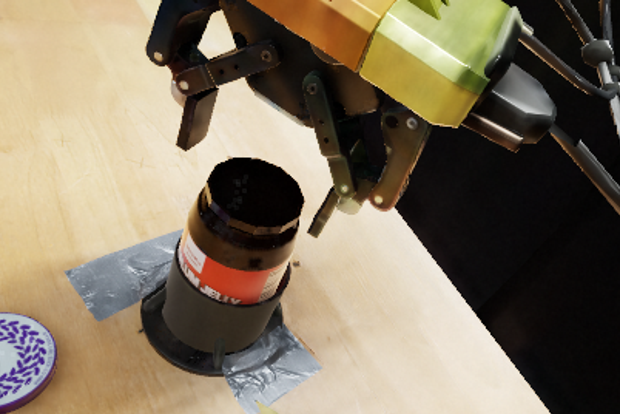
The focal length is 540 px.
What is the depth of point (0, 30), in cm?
53.1
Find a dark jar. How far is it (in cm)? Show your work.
Location: (245, 243)
Opposite edges: (214, 298), (268, 162)
Span in the image = sqrt((268 - 214)^2 + (298 - 162)^2) = 146 px
Physical span ≈ 9.3 cm
Depth = focal length * physical span / span in the image = 540 * 9.3 / 146 = 34.4 cm
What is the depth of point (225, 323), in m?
0.360
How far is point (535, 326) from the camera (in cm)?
82.8
